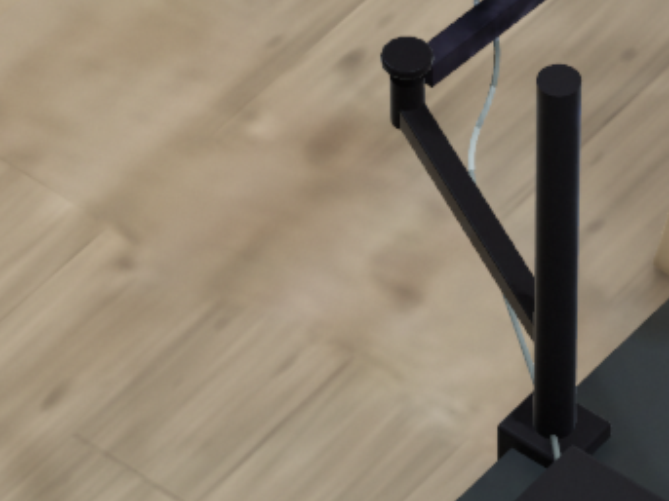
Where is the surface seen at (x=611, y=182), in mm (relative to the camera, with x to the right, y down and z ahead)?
(279, -69, 5622)

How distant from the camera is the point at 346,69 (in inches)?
225.89

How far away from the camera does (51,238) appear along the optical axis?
5.59 metres

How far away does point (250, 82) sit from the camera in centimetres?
572.8

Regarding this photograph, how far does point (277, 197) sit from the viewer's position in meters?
5.62

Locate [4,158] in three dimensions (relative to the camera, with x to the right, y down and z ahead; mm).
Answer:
(-334, -93, 5664)

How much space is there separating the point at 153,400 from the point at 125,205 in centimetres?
26.1

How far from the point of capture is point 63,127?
569.1cm

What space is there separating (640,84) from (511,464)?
1.43 metres

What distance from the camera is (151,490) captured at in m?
5.37

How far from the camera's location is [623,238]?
18.275ft

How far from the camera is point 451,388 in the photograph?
5.44 meters

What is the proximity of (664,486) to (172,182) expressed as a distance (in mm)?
1407

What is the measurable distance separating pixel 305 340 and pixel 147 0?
501mm

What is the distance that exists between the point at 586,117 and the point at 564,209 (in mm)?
1552

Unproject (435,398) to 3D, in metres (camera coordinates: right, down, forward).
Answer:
(0.099, 0.144, 5.435)

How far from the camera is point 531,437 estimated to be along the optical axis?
4.33 m

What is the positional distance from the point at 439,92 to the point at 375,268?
9.81 inches
